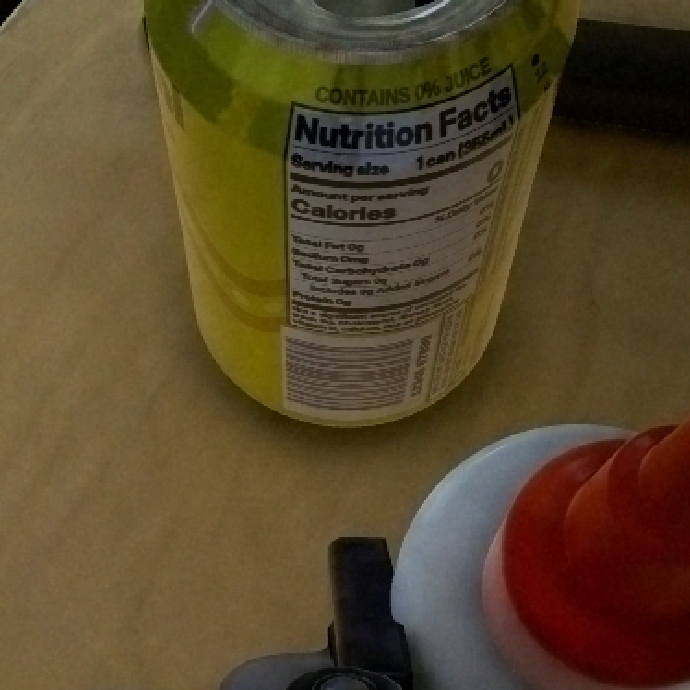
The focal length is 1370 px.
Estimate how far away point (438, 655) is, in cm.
13.8
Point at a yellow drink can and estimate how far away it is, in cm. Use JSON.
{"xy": [410, 59], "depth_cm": 18.4}
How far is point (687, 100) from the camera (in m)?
0.308
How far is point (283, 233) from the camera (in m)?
0.217
